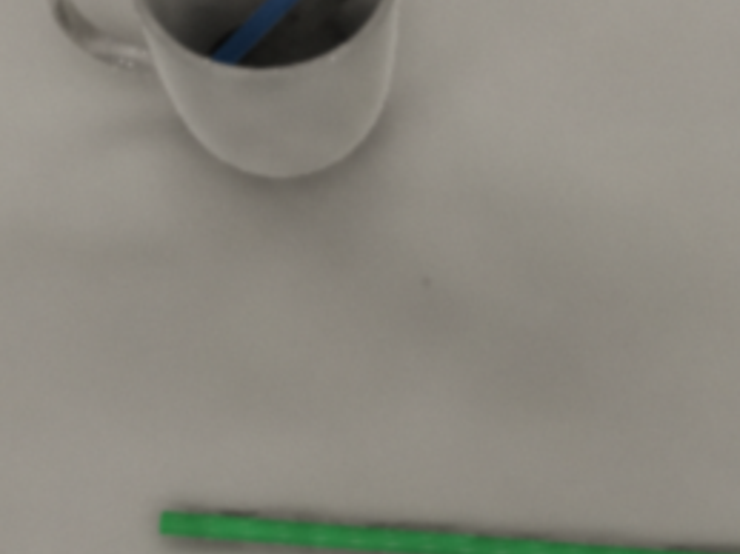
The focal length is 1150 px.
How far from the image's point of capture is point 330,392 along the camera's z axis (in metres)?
0.427

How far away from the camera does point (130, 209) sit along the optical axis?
0.455m

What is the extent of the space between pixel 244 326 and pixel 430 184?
3.67 inches

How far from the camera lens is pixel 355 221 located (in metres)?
0.453

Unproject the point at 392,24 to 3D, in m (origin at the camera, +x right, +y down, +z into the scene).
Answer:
(0.008, -0.087, 0.391)

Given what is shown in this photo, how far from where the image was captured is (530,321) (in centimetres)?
43.7

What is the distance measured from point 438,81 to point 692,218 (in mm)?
118

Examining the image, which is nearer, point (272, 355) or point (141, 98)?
point (272, 355)

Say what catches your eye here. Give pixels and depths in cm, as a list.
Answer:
- green straw (198, 526): 40.2 cm

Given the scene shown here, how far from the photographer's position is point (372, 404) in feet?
1.396

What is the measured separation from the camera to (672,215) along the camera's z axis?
1.486 ft

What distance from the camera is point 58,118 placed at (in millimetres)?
470

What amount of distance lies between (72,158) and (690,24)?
0.264m

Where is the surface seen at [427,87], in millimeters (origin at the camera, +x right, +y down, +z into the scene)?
(24, -79, 475)

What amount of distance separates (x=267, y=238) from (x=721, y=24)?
0.216 m

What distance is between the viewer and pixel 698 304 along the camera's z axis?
439 millimetres
